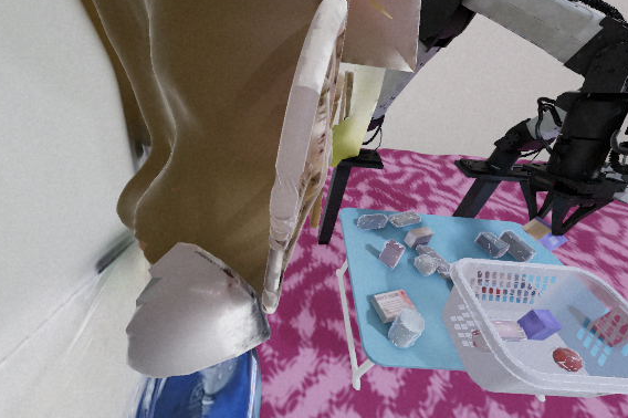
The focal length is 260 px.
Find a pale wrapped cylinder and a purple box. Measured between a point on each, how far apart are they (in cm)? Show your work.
Pale wrapped cylinder: pixel (405, 337), depth ≈ 44.8 cm
Purple box: pixel (545, 239), depth ≈ 43.3 cm
Offset in the image plane ≈ 27.9 cm
Depth offset = 44.8 − 43.3 = 1.5 cm
Distance = √(offset in the image plane² + depth offset²) = √(27.9² + 1.5²) = 27.9 cm
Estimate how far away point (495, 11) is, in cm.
40.3
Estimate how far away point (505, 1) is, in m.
0.391
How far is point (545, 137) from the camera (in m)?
0.665
